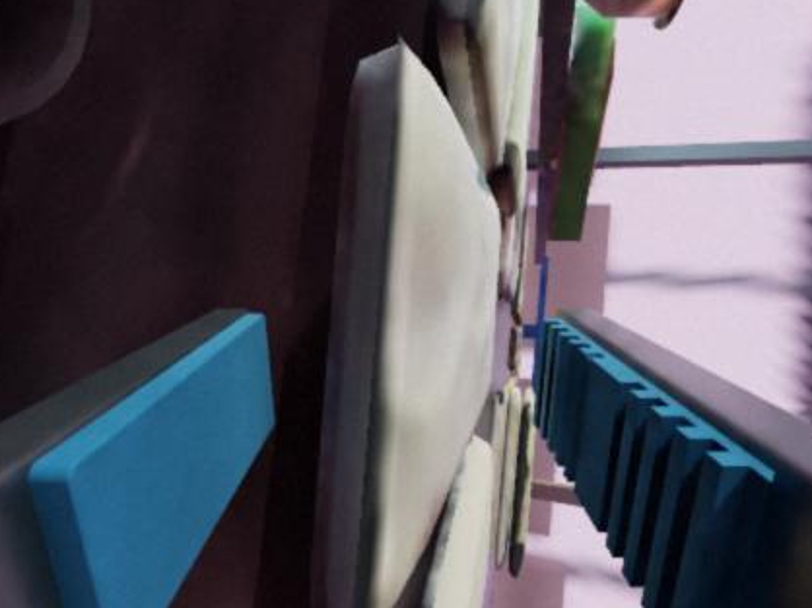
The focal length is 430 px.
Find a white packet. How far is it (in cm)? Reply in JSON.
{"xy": [395, 218], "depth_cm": 6.8}
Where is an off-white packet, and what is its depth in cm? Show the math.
Location: (509, 449)
Opposite edges: (500, 568), (515, 386)
Span in pixels = √((515 − 500)² + (568 − 386)²) = 183 px
Physical span ≈ 17.9 cm
Distance = focal length × physical span ÷ span in pixels = 430 × 17.9 ÷ 183 = 42.1 cm
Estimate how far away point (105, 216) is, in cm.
16.7
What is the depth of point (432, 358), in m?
0.079
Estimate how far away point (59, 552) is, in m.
0.033
